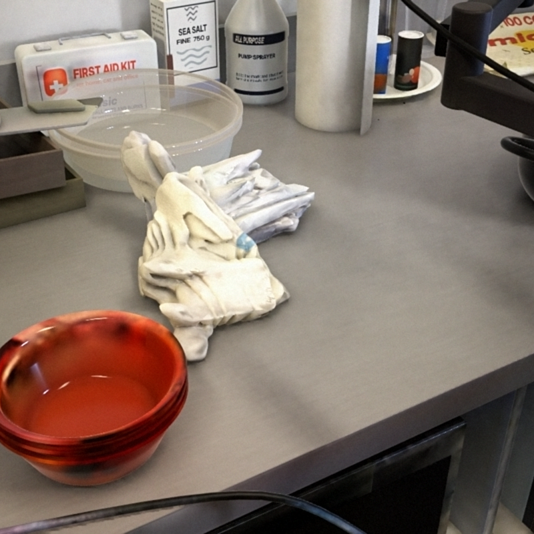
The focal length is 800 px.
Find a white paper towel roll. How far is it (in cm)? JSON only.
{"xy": [321, 45], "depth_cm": 112.6}
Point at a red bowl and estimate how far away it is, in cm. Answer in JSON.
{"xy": [86, 369], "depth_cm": 68.4}
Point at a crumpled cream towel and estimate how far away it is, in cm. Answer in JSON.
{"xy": [179, 269], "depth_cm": 77.8}
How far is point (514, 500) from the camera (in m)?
1.090
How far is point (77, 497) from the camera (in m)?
0.604
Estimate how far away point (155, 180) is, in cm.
86.8
